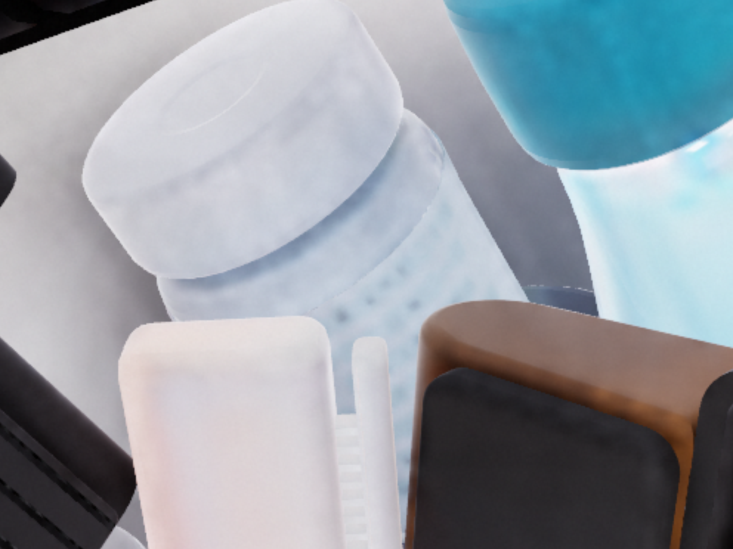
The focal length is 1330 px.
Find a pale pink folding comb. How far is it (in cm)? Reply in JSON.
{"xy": [226, 532], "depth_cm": 12.0}
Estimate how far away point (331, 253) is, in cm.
20.1
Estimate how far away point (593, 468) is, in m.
0.10
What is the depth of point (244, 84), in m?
0.21
